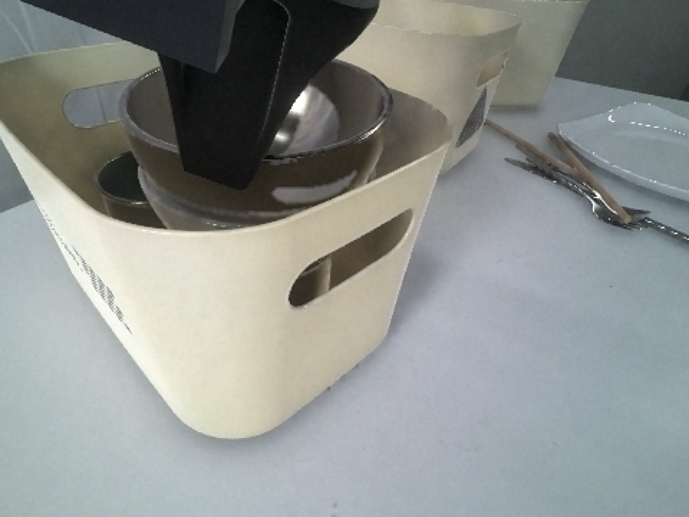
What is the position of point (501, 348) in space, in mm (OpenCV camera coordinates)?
(103, 60, 292)

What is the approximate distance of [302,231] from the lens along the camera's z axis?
5.52 inches

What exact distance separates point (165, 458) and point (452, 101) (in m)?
0.373

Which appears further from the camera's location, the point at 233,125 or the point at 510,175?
the point at 510,175

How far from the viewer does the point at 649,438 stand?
25.0 centimetres

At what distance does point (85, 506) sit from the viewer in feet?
0.625

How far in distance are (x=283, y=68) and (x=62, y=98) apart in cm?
25.9

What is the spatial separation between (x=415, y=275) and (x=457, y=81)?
18.8 centimetres

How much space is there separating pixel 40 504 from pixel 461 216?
1.232 ft

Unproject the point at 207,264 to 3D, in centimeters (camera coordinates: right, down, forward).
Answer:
(-4.3, 0.2, 13.1)

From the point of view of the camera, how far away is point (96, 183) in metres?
0.256

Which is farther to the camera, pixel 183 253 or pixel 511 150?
pixel 511 150

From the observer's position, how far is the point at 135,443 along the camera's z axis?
216mm

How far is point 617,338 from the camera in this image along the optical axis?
1.015 ft

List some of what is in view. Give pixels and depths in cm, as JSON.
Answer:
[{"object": "brown wooden chopstick", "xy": [607, 198], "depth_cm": 42.4}, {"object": "white plate", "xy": [685, 147], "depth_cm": 58.2}]

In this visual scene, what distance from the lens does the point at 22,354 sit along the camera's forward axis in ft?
0.822

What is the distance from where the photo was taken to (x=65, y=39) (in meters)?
0.417

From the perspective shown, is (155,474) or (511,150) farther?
(511,150)
